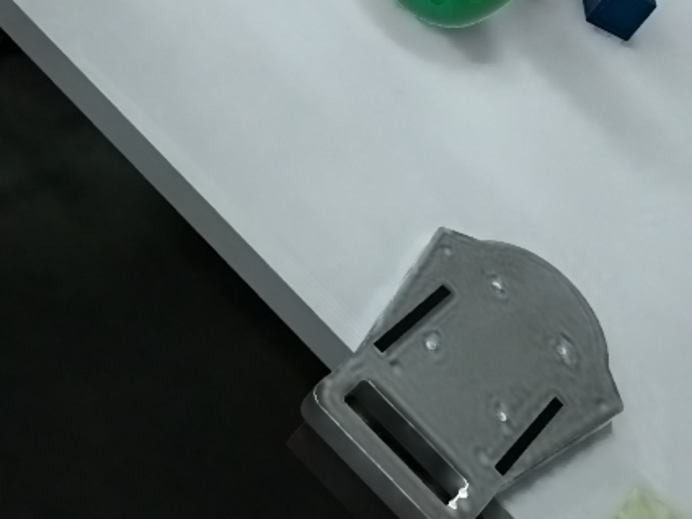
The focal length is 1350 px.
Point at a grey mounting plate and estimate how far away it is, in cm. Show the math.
Location: (474, 319)
Opposite edges: (380, 312), (531, 472)
Size in pixels = √((531 - 380)² + (472 - 312)²) = 220 px
True size ≈ 14.7 cm
Depth = focal length · true size / size in pixels = 1350 · 14.7 / 220 = 90.2 cm
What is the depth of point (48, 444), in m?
1.45
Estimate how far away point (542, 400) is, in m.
0.95
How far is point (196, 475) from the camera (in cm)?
152.0
